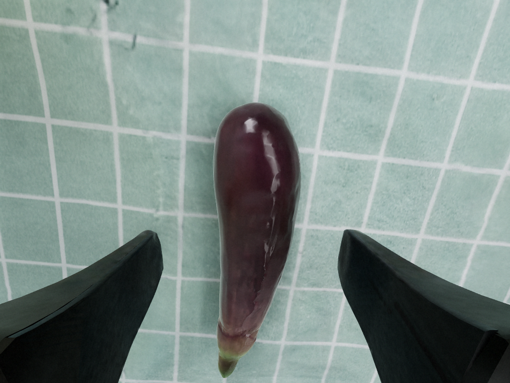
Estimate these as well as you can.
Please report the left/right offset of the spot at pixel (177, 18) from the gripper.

39mm to the left

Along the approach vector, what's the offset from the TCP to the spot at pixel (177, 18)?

54mm

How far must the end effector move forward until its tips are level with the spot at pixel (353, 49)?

55mm

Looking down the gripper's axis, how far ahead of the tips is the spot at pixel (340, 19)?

57mm

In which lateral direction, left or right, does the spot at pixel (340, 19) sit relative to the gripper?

Right

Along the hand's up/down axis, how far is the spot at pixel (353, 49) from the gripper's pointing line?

89mm up

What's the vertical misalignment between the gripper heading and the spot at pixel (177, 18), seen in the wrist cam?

102mm up

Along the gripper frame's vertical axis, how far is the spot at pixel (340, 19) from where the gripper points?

102mm up

